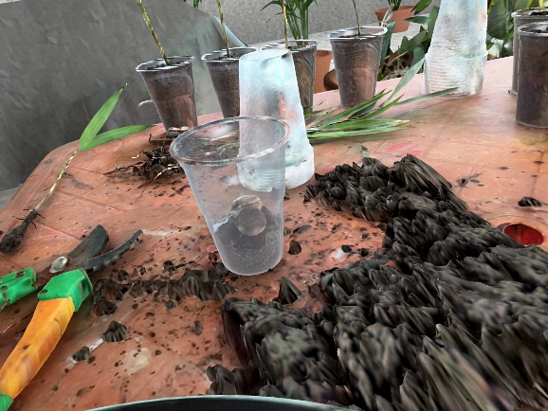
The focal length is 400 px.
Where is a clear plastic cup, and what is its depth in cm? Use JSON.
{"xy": [247, 164], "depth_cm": 21.0}
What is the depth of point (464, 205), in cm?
29.2
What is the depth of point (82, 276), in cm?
26.3
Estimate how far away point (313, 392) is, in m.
0.17
